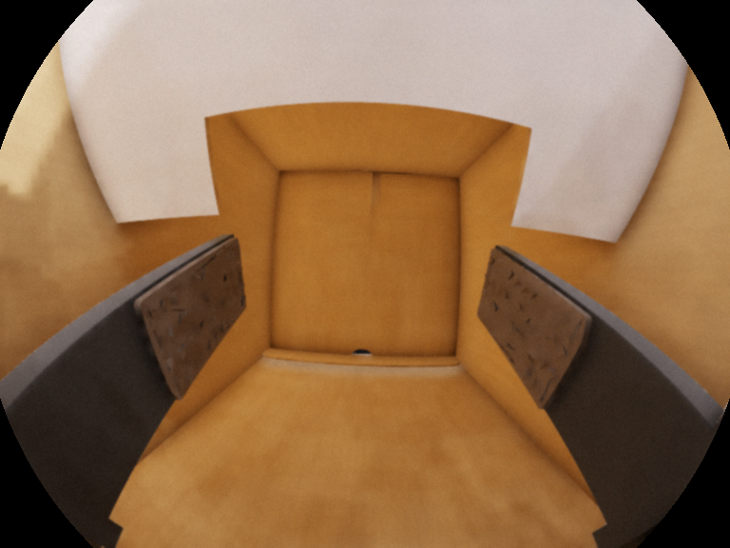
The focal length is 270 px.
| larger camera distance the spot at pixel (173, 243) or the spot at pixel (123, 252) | the spot at pixel (173, 243) |
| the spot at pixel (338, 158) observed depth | 211 mm |
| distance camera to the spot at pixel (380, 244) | 238 mm |
